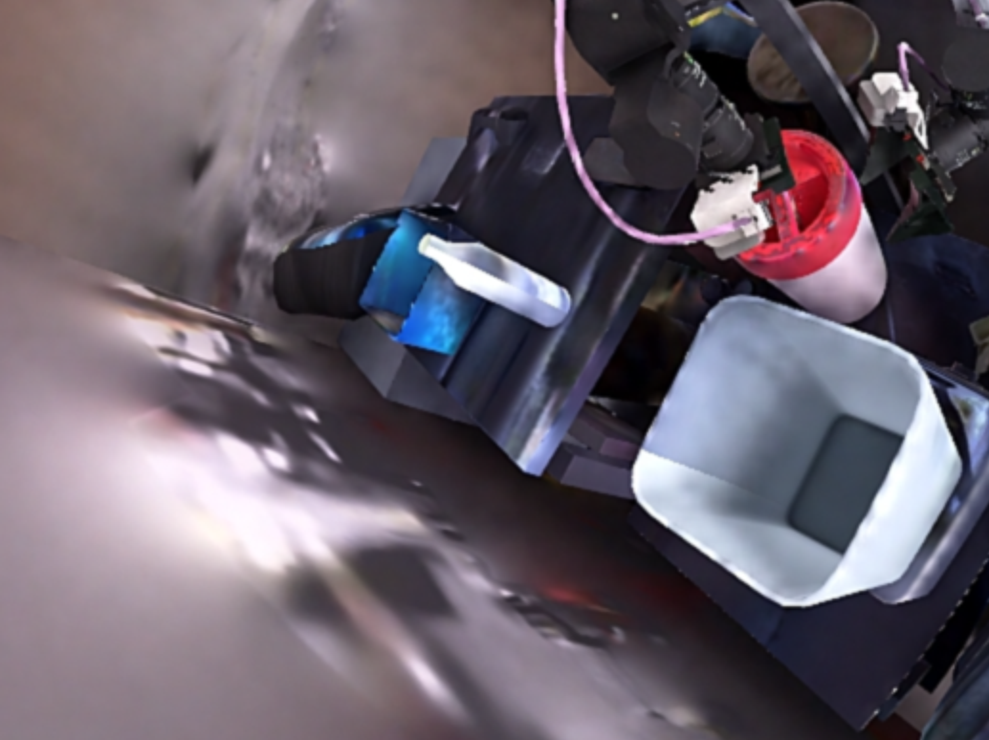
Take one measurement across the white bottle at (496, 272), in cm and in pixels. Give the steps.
Physical size ≈ 5.6 cm
Edge pixels: (484, 297), (504, 256)
Apparent size = √((504 - 484)² + (297 - 256)²) = 46 px
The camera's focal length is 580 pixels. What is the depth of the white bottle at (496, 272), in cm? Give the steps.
Distance from the camera = focal length · physical size / apparent size = 580 · 5.6 / 46 = 70.6 cm
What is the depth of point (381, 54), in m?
1.41
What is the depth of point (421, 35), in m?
1.44
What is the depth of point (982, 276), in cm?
53.3
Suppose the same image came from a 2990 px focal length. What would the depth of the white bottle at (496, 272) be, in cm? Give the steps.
Distance from the camera = focal length · physical size / apparent size = 2990 · 5.6 / 46 = 364.0 cm
